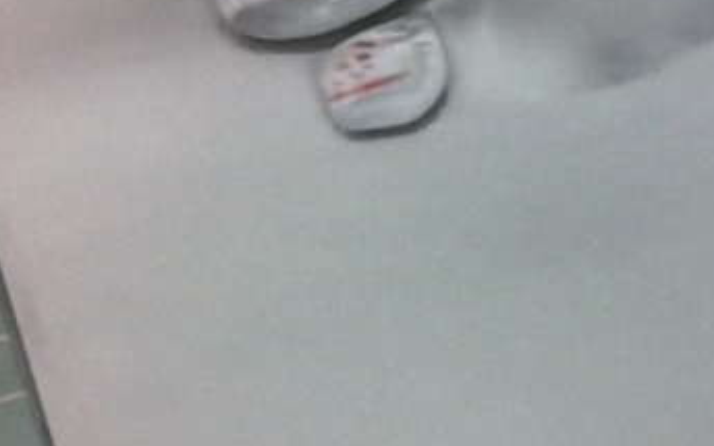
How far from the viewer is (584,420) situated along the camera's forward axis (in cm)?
72.1

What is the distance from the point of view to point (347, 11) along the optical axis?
0.873 metres

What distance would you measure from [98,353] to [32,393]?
0.045 meters

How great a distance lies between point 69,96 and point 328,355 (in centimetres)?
26.3

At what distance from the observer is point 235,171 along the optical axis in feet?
2.719

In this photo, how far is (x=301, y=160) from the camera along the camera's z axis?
829mm

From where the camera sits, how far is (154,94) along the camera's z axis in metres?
0.866

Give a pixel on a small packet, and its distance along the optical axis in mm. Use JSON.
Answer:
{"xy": [399, 77], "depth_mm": 844}

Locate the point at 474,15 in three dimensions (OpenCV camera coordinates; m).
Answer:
(0.080, -0.142, 0.884)

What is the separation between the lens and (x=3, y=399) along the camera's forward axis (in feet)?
2.449

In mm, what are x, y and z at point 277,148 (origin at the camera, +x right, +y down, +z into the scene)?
(-51, -48, 836)

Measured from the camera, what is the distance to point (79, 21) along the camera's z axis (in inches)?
35.60

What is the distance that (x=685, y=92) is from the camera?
83.7 centimetres
